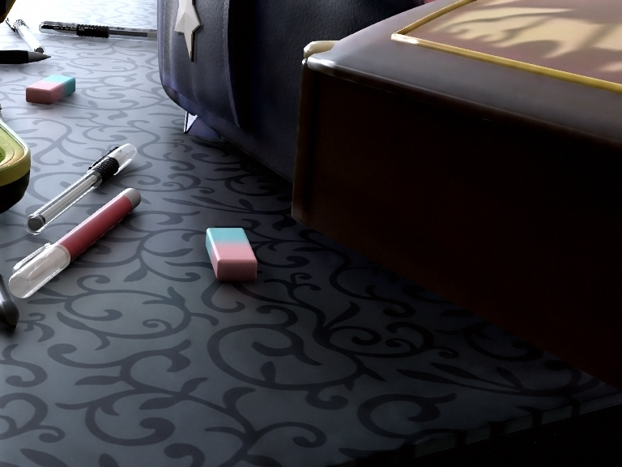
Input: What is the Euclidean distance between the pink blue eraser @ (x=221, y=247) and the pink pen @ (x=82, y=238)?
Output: 7.0 cm
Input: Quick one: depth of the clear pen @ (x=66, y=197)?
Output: 66.9 cm
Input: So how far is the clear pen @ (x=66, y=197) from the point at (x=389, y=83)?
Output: 30.5 cm
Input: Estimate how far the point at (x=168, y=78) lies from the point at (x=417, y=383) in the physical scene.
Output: 41.0 cm
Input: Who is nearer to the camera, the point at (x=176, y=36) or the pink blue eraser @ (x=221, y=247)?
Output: the pink blue eraser @ (x=221, y=247)
